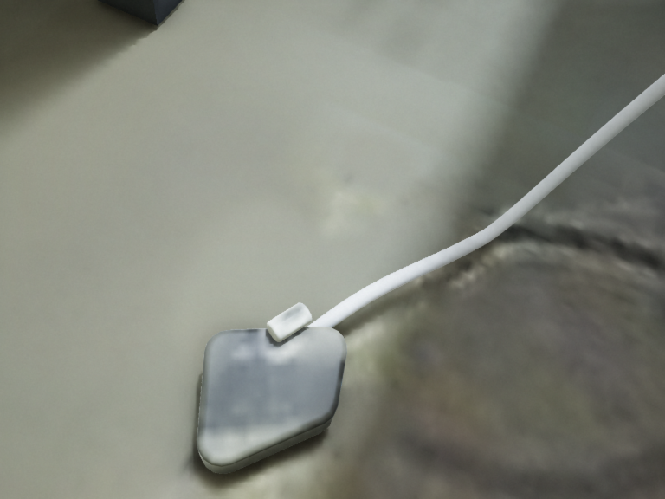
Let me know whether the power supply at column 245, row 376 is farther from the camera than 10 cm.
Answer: yes
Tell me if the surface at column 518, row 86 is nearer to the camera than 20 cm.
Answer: no
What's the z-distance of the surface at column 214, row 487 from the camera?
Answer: Along the camera's viewing axis, the surface at column 214, row 487 is 29.9 cm out.
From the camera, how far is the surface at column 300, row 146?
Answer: The surface at column 300, row 146 has a depth from the camera of 41.0 cm.
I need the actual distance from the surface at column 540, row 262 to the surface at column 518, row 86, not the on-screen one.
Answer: Going straight from the surface at column 540, row 262 to the surface at column 518, row 86 covers 15.1 cm.
